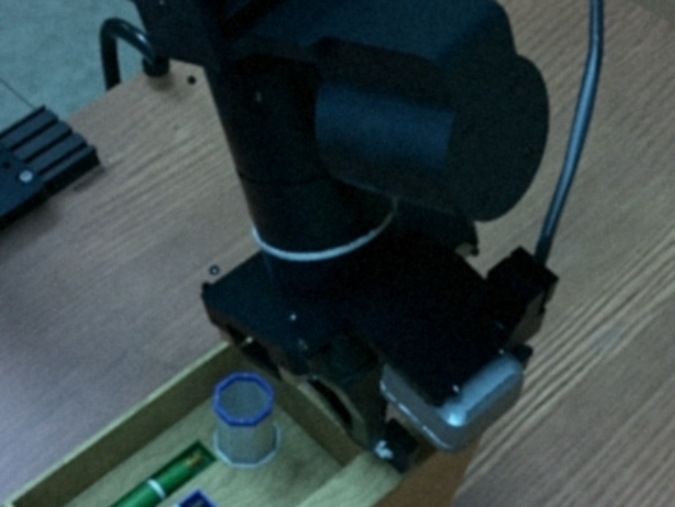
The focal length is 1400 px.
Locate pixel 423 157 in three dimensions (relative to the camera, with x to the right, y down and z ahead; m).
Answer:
(0.028, -0.031, 0.452)

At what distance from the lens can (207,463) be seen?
2.844 ft

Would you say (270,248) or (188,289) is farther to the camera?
(188,289)

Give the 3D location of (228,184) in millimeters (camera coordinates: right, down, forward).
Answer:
(-79, -50, 1013)

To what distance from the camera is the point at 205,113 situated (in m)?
1.06

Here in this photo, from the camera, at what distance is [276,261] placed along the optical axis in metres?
0.55

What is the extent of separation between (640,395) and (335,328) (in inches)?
16.64

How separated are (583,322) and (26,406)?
0.37m

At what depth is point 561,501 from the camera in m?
0.86

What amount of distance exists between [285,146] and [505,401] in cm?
12.5

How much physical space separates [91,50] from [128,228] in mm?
1216

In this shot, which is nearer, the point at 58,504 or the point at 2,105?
the point at 58,504

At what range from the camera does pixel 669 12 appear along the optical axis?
1.12 meters

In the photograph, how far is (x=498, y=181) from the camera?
470 mm

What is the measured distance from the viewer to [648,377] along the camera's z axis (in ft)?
3.01

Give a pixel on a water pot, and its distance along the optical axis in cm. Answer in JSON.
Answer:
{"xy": [249, 395], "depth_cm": 85.9}

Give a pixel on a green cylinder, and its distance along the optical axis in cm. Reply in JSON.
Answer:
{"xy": [135, 506], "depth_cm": 83.3}

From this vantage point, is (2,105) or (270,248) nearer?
(270,248)

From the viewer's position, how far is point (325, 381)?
0.56 meters
